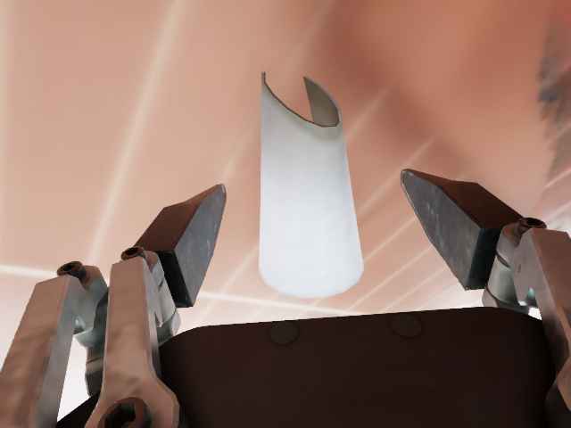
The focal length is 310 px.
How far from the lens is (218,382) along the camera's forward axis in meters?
0.04

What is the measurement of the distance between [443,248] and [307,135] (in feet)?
0.18

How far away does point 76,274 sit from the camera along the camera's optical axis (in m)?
0.07

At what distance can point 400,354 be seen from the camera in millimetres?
45

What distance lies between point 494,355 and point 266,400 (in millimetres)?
32

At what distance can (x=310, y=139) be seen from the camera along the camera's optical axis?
88 mm

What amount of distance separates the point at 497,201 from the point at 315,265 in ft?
0.25

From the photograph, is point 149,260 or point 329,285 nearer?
point 149,260

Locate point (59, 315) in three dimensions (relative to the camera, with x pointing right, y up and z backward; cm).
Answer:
(-3.7, -1.7, -5.0)

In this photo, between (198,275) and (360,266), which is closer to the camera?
(198,275)

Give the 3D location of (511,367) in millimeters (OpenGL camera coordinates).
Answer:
(30, -21, -41)

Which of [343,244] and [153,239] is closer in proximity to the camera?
[153,239]

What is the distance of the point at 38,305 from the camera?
0.171ft

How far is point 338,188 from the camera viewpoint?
4.13 inches

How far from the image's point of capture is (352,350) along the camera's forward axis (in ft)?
0.15

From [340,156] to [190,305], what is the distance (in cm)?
6.4

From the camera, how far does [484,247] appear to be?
0.254 feet
